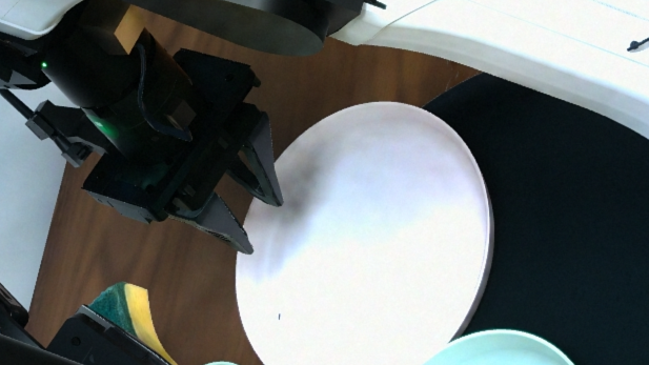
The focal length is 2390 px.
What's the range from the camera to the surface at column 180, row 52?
About 4.5 ft.
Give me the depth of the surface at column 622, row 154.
About 4.5 ft.
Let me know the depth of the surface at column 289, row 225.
About 4.9 ft.
